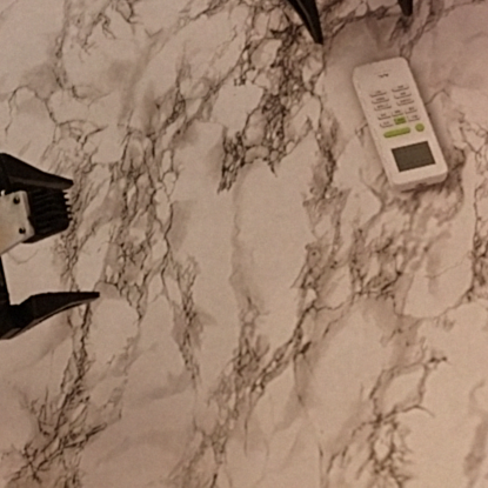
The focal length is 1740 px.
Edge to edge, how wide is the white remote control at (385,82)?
0.06 meters

